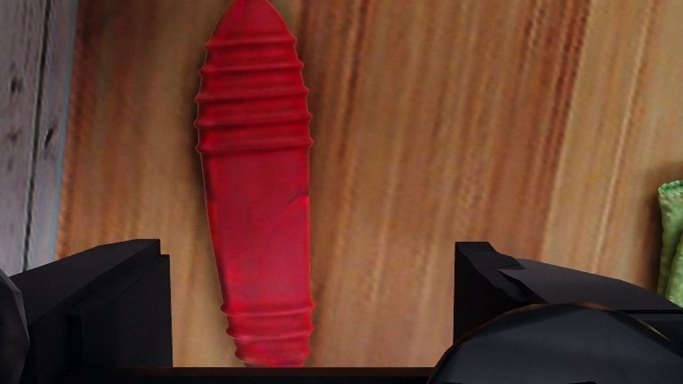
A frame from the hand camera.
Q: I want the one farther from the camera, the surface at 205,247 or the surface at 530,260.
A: The surface at 205,247
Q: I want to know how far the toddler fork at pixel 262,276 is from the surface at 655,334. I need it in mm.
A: 89mm
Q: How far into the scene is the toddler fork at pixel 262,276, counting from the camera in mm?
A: 142mm
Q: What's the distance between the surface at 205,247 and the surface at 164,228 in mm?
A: 10mm
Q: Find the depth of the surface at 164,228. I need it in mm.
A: 158mm
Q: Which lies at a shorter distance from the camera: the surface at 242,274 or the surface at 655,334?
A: The surface at 655,334
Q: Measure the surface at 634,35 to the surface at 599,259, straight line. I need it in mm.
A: 48mm
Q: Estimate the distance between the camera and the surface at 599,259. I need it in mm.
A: 152mm
